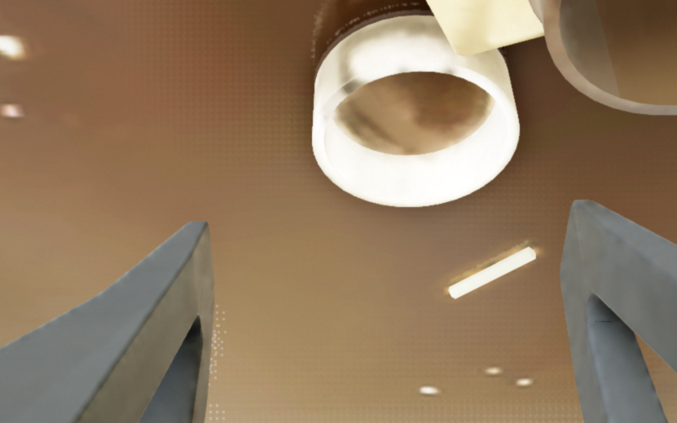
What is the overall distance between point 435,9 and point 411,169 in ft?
0.151

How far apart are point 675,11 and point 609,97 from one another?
0.019 meters

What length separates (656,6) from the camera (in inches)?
4.60

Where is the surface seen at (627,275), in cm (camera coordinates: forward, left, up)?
(11.4, -3.4, -0.8)

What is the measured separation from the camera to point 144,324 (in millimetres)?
97

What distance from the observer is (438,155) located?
0.183 metres

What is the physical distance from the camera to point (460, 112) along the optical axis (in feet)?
0.577

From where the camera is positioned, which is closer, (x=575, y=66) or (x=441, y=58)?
(x=575, y=66)

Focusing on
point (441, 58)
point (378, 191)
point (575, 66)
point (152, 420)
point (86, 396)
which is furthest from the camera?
point (378, 191)

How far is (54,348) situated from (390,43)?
8.5 cm

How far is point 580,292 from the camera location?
0.134m

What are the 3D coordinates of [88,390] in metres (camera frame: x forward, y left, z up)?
(0.081, 0.021, -0.015)

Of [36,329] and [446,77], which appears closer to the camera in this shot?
[36,329]

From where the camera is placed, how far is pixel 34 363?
8.7 cm

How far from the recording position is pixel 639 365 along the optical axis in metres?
0.127

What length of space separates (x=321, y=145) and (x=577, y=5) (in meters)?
0.063

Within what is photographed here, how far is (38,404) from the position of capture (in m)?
0.078
